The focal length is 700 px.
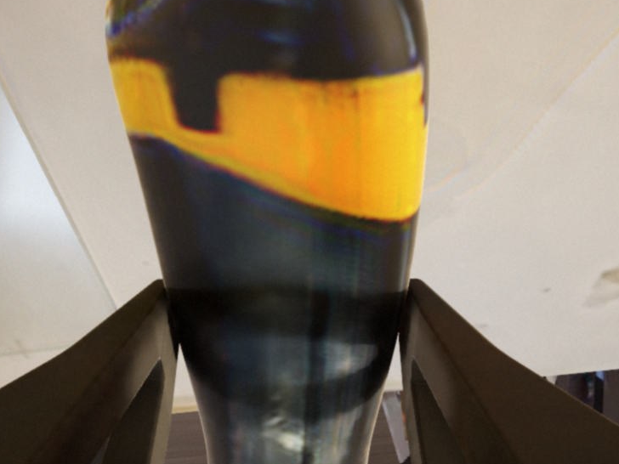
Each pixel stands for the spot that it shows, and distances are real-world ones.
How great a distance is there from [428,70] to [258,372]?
0.192 feet

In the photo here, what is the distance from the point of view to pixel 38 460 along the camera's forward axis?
6.7 centimetres

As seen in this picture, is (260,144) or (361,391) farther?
(361,391)

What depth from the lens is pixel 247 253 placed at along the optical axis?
10.3cm

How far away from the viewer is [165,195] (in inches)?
3.94

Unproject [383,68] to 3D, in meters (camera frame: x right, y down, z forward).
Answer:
(0.009, -0.020, 0.085)

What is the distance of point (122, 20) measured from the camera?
0.280 feet

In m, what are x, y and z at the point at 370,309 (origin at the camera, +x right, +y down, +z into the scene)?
(0.010, 0.012, 0.110)

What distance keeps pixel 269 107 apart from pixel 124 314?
40mm

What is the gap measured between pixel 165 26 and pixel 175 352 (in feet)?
0.208

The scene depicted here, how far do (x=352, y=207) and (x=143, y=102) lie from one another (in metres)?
0.031

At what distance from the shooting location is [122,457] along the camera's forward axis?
0.109m

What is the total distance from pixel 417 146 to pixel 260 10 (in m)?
0.029

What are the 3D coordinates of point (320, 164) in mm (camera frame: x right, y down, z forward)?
(2, -9, 92)

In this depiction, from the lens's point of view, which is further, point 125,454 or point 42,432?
point 125,454

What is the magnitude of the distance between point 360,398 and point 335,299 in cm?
2.7

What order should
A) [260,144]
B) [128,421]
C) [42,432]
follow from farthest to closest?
[128,421] > [260,144] > [42,432]

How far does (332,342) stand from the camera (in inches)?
4.47

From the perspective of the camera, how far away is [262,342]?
115 millimetres

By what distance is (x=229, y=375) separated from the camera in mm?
122

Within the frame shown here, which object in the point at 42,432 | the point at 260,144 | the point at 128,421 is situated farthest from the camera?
the point at 128,421

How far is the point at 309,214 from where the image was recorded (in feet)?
0.319
